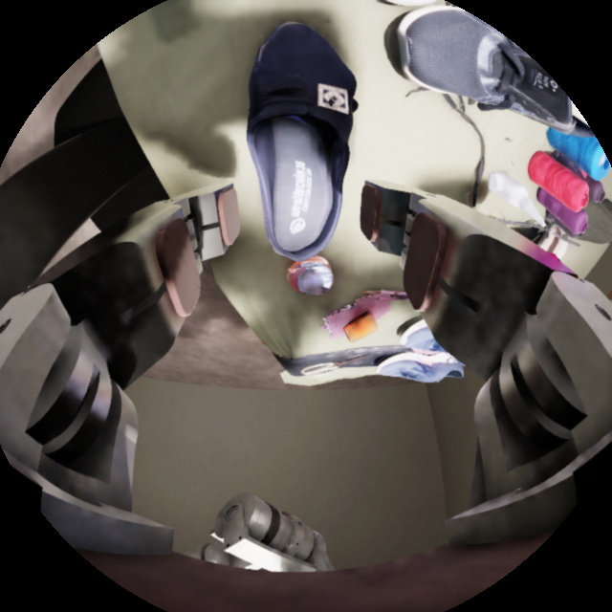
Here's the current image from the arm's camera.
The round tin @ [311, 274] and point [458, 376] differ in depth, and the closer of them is the round tin @ [311, 274].
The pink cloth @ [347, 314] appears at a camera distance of 40.0 cm.
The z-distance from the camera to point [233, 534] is 16.5 cm.
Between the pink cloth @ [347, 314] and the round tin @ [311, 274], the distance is 12.1 cm.
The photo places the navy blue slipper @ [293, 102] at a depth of 12.6 cm.
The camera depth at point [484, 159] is 17.9 cm.
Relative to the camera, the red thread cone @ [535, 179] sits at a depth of 17.2 cm.
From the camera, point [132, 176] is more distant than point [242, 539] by 15.3 cm.
